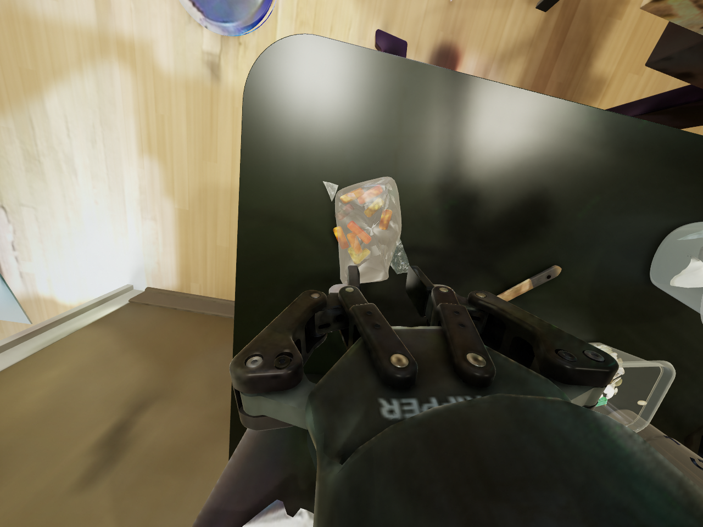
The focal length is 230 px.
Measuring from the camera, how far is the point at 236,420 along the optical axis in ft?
1.382

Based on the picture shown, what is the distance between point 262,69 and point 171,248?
1.062 metres

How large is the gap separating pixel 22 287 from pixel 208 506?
163.3 cm

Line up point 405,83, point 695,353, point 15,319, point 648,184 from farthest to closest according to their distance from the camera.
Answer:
point 15,319 → point 695,353 → point 648,184 → point 405,83

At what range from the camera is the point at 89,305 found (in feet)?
2.935

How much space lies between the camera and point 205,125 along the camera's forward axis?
87.5 cm

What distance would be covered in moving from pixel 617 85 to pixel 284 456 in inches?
60.03

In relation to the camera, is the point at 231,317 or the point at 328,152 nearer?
the point at 328,152

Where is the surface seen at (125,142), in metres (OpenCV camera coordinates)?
(-0.879, -0.471, 0.887)

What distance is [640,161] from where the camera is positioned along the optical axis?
11.49 inches

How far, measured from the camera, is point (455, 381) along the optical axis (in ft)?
0.243

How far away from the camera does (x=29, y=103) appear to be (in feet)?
2.753

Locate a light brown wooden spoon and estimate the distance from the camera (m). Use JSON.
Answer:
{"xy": [541, 276], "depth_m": 0.332}

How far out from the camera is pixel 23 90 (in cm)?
82.7

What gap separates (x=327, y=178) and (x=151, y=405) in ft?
2.562

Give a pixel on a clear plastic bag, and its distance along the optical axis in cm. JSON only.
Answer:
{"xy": [379, 208], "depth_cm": 27.3}

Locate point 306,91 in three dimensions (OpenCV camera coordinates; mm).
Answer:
(-52, -196, 260)

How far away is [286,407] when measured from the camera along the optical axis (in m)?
0.072

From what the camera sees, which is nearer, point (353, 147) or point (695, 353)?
point (353, 147)
